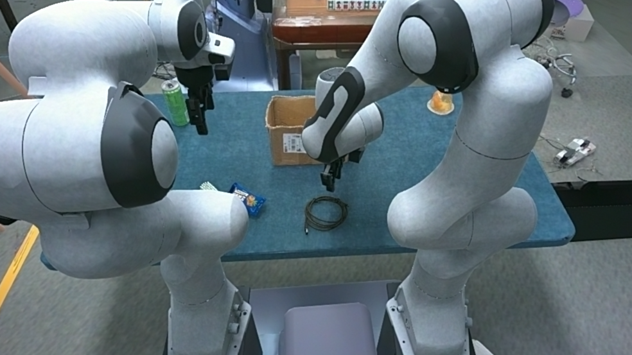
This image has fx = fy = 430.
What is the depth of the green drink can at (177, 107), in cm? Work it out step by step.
Actual size ≈ 15.0 cm
Endpoints: (168, 80), (183, 125)
Size in the image = √((183 - 168)² + (125 - 80)²) = 47 px
Distance = focal length · actual size / size in the image = 430 · 15.0 / 47 = 137.2 cm
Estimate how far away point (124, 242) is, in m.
0.458
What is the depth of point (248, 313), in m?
0.977
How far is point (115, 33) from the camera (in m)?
0.441
